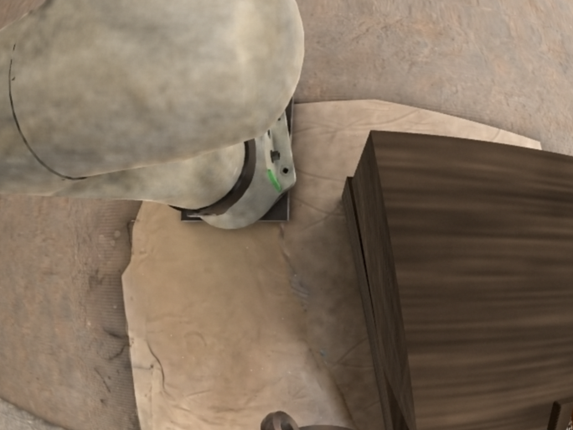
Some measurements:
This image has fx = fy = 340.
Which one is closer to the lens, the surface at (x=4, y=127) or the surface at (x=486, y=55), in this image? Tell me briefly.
The surface at (x=4, y=127) is closer to the camera.
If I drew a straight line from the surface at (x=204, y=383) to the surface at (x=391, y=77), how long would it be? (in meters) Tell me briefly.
My estimate is 0.590 m.
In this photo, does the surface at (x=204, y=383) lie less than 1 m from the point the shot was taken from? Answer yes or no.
yes
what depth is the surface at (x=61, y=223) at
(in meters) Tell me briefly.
About 0.569 m.
